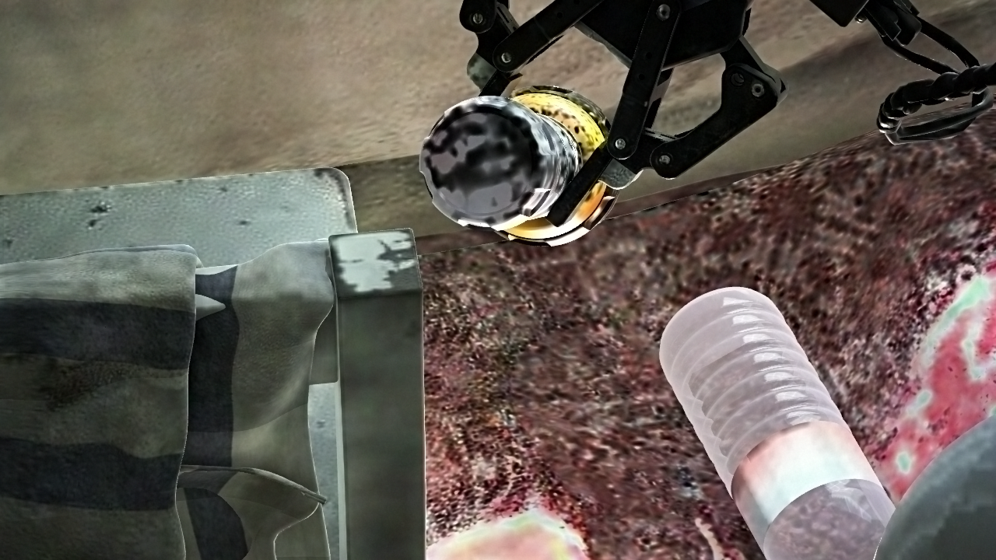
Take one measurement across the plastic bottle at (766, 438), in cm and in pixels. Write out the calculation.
True size ≈ 6.2 cm
Edges: (715, 468), (832, 401)
Size in the image = √((832 − 715)² + (468 − 401)²) = 135 px
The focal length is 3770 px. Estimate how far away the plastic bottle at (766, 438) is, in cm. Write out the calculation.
Depth = focal length × true size ÷ size in the image = 3770 × 6.2 ÷ 135 = 173.1 cm
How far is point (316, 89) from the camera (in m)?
1.79
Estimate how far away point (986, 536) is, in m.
0.87
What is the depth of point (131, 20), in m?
1.74
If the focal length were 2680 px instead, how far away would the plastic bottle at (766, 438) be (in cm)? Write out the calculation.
Depth = focal length × true size ÷ size in the image = 2680 × 6.2 ÷ 135 = 123.1 cm
